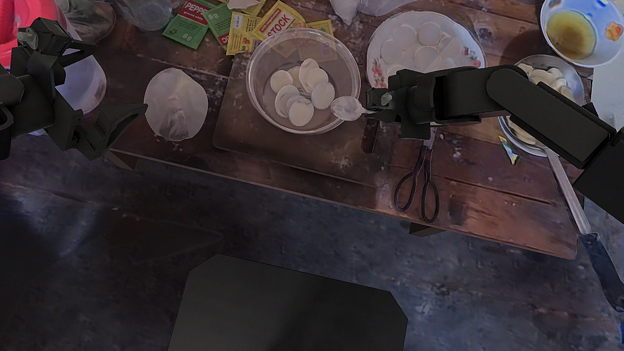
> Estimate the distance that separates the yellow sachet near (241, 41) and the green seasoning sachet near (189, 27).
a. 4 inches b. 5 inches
a
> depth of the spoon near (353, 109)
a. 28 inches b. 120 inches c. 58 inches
a
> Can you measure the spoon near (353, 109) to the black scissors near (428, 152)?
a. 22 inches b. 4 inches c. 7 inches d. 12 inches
c
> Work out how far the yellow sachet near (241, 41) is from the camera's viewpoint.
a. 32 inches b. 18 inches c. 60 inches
a
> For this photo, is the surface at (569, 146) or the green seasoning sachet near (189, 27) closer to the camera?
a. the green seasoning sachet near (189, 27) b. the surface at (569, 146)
b
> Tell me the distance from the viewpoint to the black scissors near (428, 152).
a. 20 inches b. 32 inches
b
